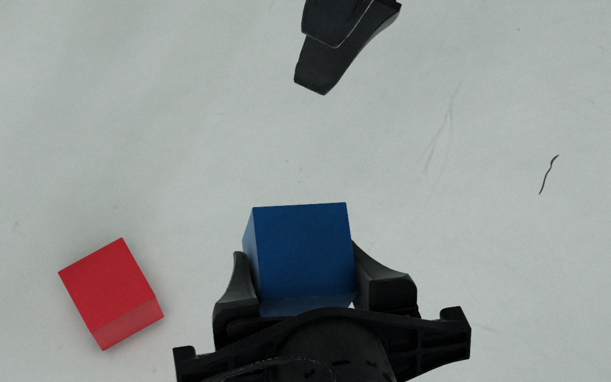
### Can you estimate how wide the red cube near [108, 277] actually is (metres)? No need to be exact. Tell me briefly.
The red cube near [108, 277] is approximately 0.05 m in width.

### How far away from the viewer does the red cube near [108, 277] sit (metres)? No need to be exact. Tell me briefly.
The distance from the camera to the red cube near [108, 277] is 0.81 m.

